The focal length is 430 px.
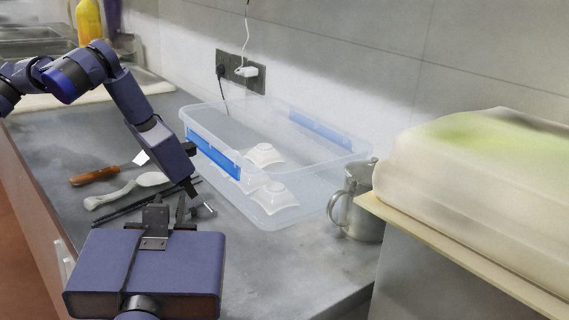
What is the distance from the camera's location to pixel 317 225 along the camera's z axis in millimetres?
867

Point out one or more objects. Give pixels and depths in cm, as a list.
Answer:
- black chopstick (118,210): 85.7 cm
- white square dish (262,158): 107.1 cm
- grey peeler (190,214): 85.3 cm
- spatula (139,158): 106.1 cm
- flat board (543,302): 36.5 cm
- white rice paddle (155,177): 98.5 cm

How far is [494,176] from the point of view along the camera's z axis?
0.41 m

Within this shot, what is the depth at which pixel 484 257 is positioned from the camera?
417mm

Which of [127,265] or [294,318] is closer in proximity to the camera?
[127,265]

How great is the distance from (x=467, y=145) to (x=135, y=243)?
0.36 meters

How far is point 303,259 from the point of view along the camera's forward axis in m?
0.77

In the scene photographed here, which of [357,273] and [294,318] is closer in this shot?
[294,318]

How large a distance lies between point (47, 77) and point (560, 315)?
2.121 feet

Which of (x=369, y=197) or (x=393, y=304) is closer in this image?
(x=369, y=197)

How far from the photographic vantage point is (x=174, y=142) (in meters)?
0.70

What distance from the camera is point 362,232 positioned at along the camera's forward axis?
2.661ft

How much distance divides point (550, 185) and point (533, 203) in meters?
0.02

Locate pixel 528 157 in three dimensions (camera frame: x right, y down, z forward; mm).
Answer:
(248, -3, 437)

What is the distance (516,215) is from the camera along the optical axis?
15.61 inches

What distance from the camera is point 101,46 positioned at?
632 millimetres

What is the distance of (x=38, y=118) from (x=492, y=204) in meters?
1.29

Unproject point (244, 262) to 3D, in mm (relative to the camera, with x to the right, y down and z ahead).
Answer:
(-70, 179, 749)
